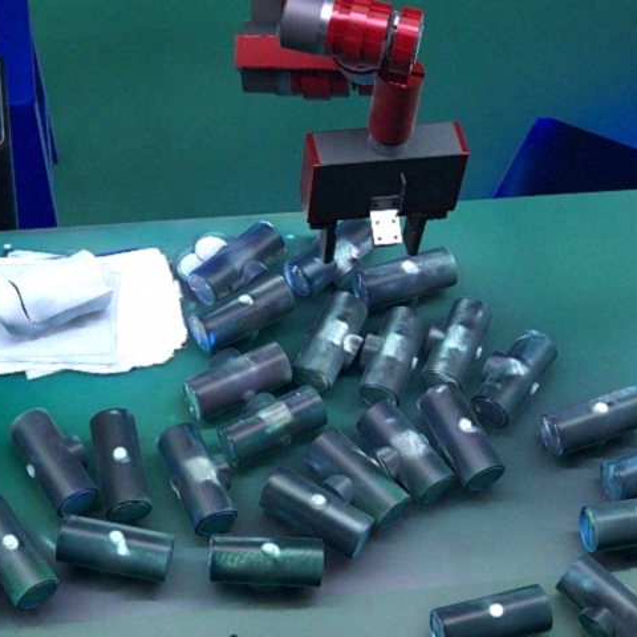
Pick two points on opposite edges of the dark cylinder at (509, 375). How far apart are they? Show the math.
Real size ≈ 6.1 cm
Edges: (488, 358), (533, 393)
Apparent size = √((533 − 488)² + (393 − 358)²) = 57 px
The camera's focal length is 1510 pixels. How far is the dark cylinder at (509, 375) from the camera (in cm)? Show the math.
Depth = focal length × real size / apparent size = 1510 × 6.1 / 57 = 161.6 cm
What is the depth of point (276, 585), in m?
1.495
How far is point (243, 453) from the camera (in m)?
1.543
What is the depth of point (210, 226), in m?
1.757
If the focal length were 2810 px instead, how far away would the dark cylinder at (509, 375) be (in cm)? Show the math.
Depth = focal length × real size / apparent size = 2810 × 6.1 / 57 = 300.7 cm
